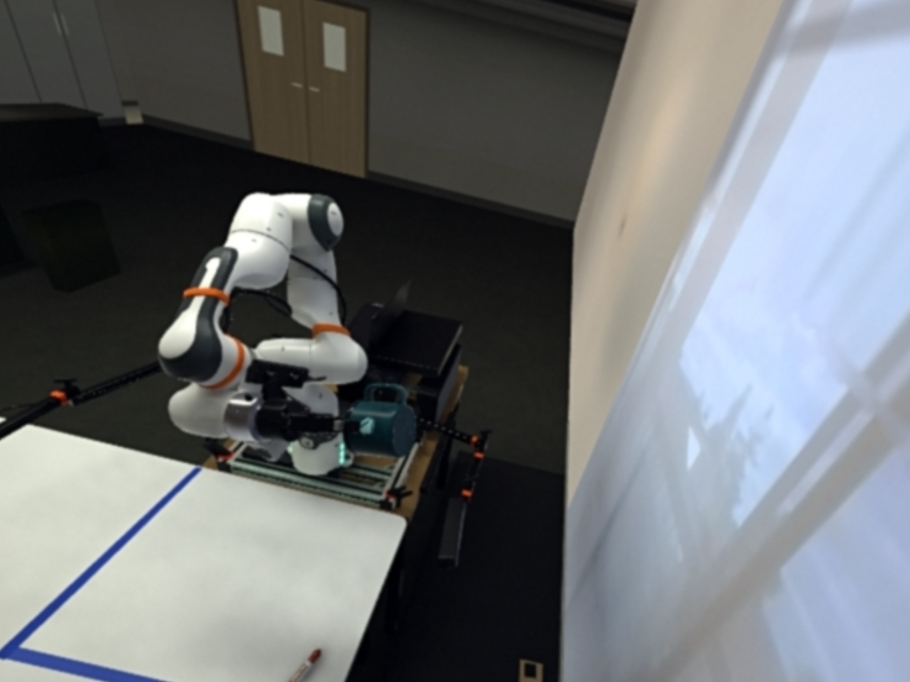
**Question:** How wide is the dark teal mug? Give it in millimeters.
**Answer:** 124 millimeters

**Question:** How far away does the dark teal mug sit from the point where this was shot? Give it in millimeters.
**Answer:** 746 millimeters

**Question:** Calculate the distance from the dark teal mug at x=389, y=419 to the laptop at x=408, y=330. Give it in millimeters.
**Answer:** 881 millimeters

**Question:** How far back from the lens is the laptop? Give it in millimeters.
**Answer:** 1569 millimeters

